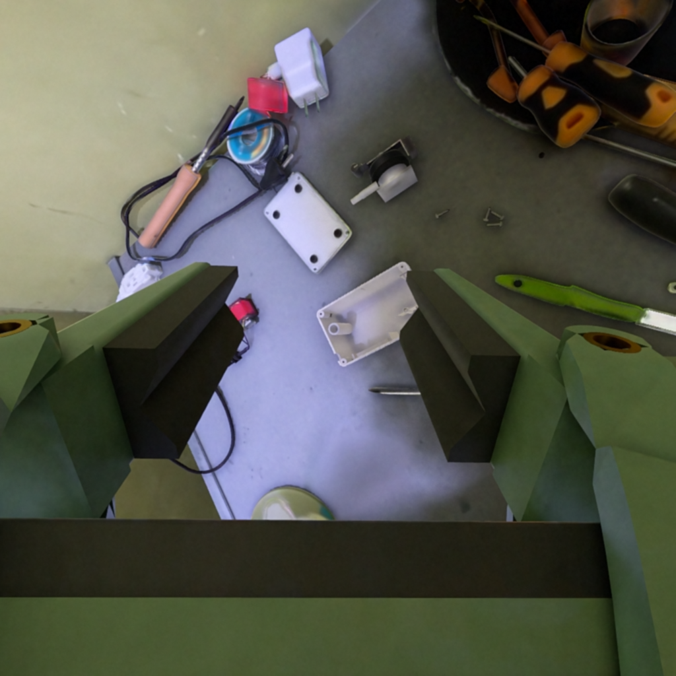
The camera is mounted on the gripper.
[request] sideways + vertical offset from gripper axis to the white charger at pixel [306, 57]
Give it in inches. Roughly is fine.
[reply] 1 in left and 5 in up
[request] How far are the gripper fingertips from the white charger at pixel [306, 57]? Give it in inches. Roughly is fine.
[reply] 13 in
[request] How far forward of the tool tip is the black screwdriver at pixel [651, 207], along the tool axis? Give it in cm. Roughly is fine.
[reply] 16 cm
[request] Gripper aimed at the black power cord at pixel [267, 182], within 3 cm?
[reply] nope
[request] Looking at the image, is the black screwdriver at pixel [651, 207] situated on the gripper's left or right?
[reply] right
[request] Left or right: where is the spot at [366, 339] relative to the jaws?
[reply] right
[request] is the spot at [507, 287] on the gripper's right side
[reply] yep
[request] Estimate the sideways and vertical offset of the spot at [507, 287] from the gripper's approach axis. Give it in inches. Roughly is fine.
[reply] 6 in right and 2 in down
